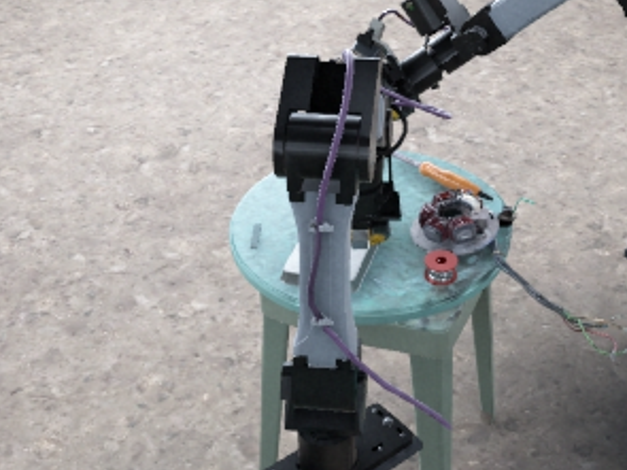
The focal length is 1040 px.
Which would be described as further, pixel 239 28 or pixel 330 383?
pixel 239 28

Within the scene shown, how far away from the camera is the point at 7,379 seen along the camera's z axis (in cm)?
198.4

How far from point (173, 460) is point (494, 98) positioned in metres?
1.409

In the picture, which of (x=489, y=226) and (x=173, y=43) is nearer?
(x=489, y=226)

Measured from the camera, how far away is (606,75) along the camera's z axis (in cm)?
283.7

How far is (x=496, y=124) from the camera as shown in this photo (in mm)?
2653

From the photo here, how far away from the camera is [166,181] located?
2.502 meters

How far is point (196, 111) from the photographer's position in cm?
276.6

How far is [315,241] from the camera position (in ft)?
3.255

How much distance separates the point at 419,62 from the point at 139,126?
1.345m

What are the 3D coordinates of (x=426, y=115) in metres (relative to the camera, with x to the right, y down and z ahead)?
(0.294, -0.310, 2.701)

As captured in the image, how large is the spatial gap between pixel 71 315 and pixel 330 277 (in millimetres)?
1221

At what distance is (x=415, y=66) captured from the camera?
151.7 cm

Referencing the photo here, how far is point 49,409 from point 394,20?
1743mm

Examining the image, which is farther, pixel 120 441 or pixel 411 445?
pixel 120 441

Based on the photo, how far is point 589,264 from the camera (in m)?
2.181

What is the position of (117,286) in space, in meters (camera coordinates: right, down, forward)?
(-0.407, 0.106, 2.193)
